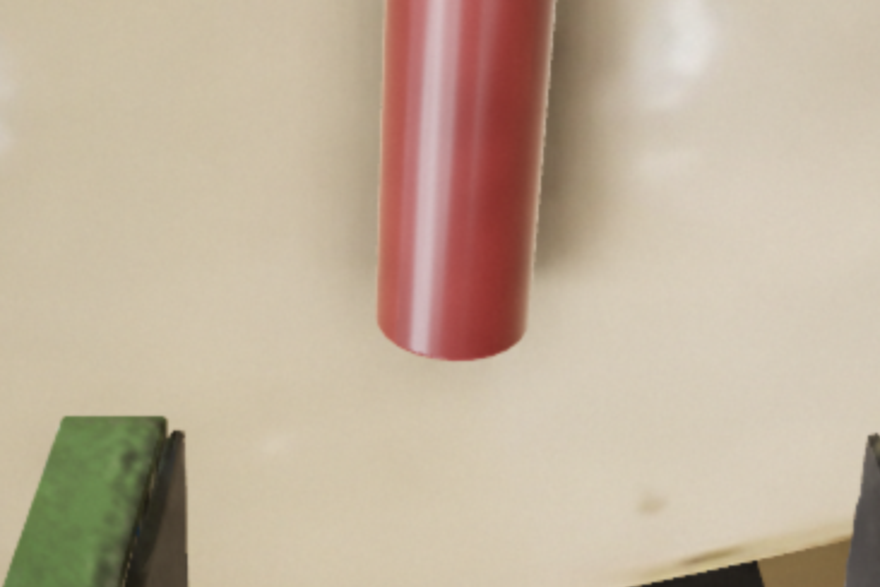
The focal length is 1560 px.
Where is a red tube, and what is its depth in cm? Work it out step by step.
Location: (460, 203)
Opposite edges: (382, 70), (550, 75)
Size in the image = sqrt((550 - 382)^2 + (75 - 70)^2) = 168 px
Real size: about 1.7 cm
Distance from the camera = focal length * real size / size in the image = 1560 * 1.7 / 168 = 15.8 cm
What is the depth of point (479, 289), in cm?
16.7
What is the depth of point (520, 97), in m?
0.158
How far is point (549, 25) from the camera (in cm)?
15.8
